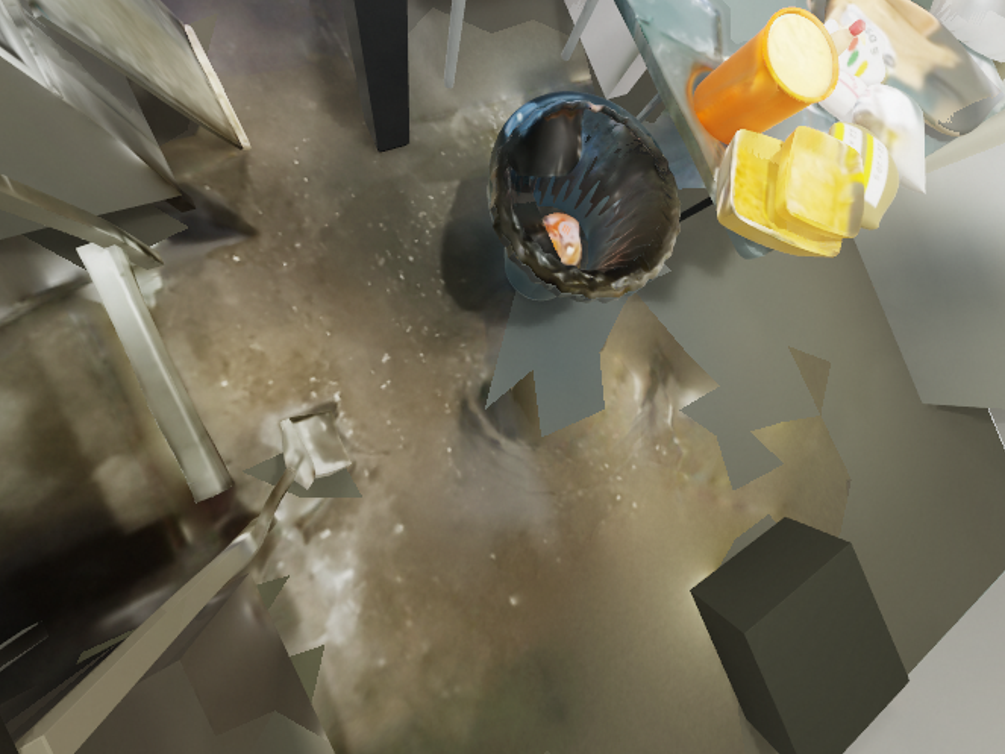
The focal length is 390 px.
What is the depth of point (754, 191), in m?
0.880
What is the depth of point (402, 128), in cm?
129.3
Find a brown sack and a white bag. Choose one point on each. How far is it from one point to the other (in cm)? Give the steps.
Brown sack: at (913, 40), depth ≈ 103.6 cm
White bag: at (895, 132), depth ≈ 97.1 cm
Difference in the image plane ≈ 29.7 cm
Depth difference = 103.6 - 97.1 = 6.5 cm
Distance = √(difference in the image plane² + depth difference²) = √(29.7² + 6.5²) = 30.4 cm
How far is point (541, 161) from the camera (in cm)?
100.1
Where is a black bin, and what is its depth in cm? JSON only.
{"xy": [547, 135], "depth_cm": 98.5}
